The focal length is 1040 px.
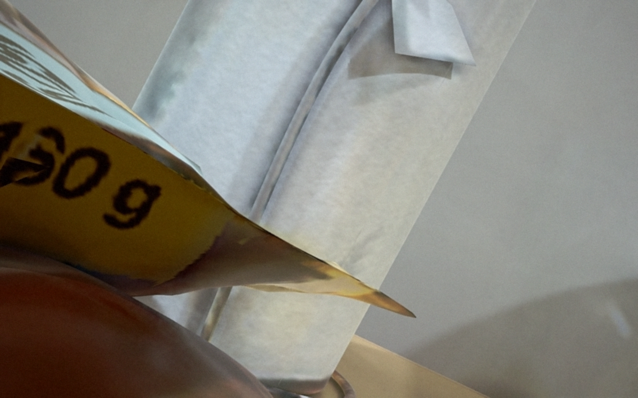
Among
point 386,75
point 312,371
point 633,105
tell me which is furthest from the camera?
point 633,105

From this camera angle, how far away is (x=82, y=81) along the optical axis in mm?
310

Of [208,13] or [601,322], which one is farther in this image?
[601,322]

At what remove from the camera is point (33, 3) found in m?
0.756

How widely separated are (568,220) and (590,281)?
4.5cm

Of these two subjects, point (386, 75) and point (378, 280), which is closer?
point (386, 75)

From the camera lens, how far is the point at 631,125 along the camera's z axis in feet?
2.357

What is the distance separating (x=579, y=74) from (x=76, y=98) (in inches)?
19.85

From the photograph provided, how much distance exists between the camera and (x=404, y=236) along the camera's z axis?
18.68 inches

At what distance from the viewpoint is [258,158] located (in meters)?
0.423

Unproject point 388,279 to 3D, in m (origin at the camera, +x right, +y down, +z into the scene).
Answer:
(0.049, 0.057, 0.735)

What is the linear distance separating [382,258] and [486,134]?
28.9 cm

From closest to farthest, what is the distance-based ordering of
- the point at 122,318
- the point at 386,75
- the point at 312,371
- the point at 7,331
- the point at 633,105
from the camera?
the point at 7,331
the point at 122,318
the point at 386,75
the point at 312,371
the point at 633,105

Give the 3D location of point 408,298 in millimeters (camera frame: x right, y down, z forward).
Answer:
(63, 70, 734)

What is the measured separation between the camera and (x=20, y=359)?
0.727 feet

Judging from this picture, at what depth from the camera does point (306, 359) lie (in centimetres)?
45.2

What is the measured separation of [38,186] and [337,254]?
18.5 cm

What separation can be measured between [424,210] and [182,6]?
0.226 meters

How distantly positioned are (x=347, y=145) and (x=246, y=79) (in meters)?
0.049

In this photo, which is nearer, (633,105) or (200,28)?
(200,28)

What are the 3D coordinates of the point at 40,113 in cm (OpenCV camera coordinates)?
(-6.9, -2.1, 25.8)

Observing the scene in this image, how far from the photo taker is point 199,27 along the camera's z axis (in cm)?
44.4

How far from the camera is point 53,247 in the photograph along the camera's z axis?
0.957ft
